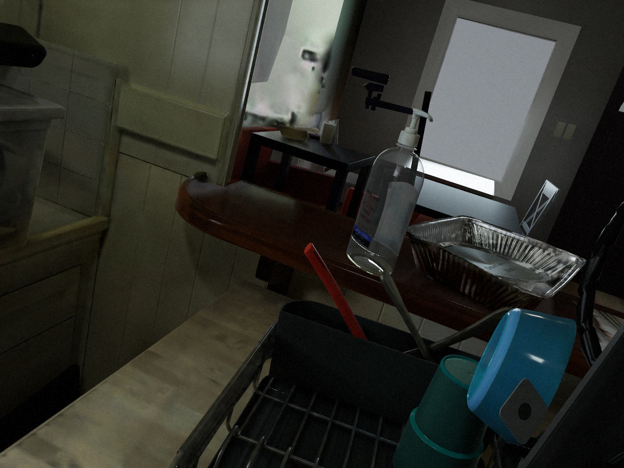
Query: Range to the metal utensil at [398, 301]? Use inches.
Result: The depth is 25.3 inches.
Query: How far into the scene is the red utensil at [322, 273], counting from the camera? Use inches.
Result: Roughly 23.9 inches from the viewpoint.
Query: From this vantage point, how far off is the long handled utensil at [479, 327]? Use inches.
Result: About 25.0 inches from the camera.
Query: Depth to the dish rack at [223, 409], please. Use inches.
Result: It's about 22.1 inches away.
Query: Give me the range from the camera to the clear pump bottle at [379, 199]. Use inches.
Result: 32.1 inches or so.
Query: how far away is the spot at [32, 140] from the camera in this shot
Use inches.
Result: Looks like 35.4 inches.
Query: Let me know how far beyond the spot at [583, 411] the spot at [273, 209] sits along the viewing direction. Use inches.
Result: Roughly 30.7 inches farther from the camera.
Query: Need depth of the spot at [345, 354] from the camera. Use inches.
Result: Approximately 25.5 inches.
